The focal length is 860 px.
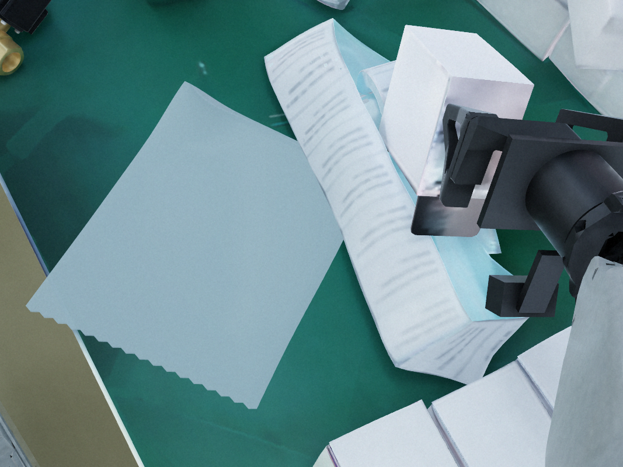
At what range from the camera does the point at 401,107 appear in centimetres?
71.5

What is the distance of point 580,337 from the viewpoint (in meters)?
0.41

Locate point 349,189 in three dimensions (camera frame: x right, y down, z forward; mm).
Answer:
(33, -38, 739)

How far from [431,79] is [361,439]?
0.905 feet

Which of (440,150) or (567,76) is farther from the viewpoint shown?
(567,76)

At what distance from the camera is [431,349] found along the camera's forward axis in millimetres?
684

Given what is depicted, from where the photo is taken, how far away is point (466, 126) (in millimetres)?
532

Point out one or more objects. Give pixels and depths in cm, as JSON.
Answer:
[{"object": "flat grey sheet", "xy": [200, 234], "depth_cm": 74.7}]

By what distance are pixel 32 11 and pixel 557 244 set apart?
53.9 cm

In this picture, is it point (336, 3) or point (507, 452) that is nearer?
point (507, 452)

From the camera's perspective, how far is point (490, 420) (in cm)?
60.2

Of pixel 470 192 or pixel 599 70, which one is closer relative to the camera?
pixel 470 192

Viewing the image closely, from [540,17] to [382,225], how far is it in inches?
11.68

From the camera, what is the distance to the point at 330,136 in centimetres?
75.7

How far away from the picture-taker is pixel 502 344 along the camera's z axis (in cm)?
70.1

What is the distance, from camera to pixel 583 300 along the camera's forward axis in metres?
0.44

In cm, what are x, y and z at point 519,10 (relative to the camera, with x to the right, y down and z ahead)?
(21.0, -22.4, 86.3)

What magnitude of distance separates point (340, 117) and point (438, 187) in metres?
0.13
